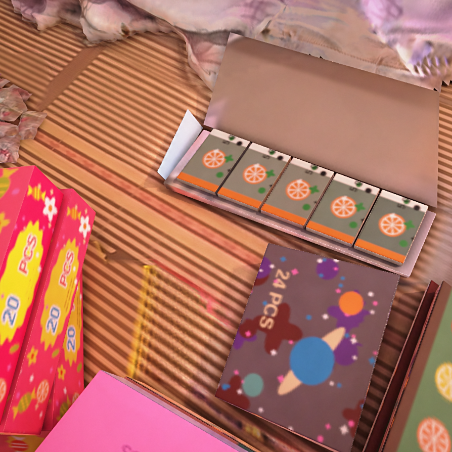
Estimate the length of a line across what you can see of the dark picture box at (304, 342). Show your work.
Physical size ≈ 14.5 cm
Endpoints: (281, 427), (329, 257)
Size in the image = √((329 − 281)² + (427 − 257)²) = 177 px
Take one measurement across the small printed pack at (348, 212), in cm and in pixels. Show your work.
Physical size ≈ 4.8 cm
Endpoints: (321, 198), (364, 220)
Size in the image = √((364 − 321)² + (220 − 198)²) = 48 px
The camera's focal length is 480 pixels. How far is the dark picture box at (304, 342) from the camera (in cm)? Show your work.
Distance = focal length × physical size / size in the image = 480 × 14.5 / 177 = 39.3 cm
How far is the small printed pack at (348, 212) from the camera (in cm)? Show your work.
Distance = focal length × physical size / size in the image = 480 × 4.8 / 48 = 48.0 cm
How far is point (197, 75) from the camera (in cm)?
62.3
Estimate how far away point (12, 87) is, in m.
0.637
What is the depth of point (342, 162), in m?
0.514
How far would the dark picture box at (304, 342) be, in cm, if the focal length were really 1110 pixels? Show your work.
Distance = focal length × physical size / size in the image = 1110 × 14.5 / 177 = 90.9 cm
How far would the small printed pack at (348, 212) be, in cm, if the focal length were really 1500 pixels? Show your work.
Distance = focal length × physical size / size in the image = 1500 × 4.8 / 48 = 150.0 cm
